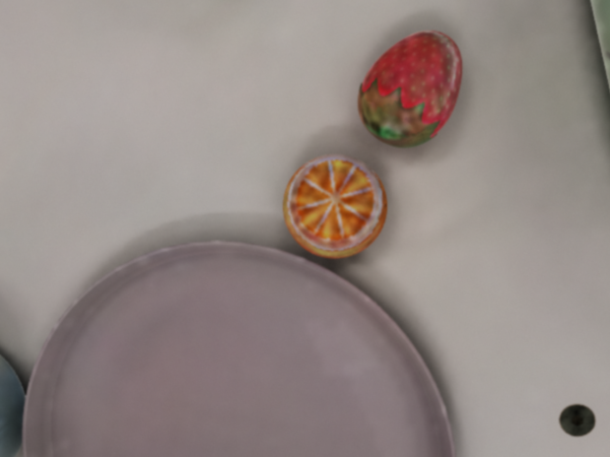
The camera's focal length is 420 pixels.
(1) Range to the pink red strawberry at (x=412, y=101)? In m, please.
Solution: Approx. 0.199 m.
(2) which of pixel (x=141, y=282) and pixel (x=438, y=91) does the camera see from farther away
Solution: Pixel (x=141, y=282).
(3) Is pixel (x=197, y=56) in excess of 0.6 m from the lens?
Solution: No.
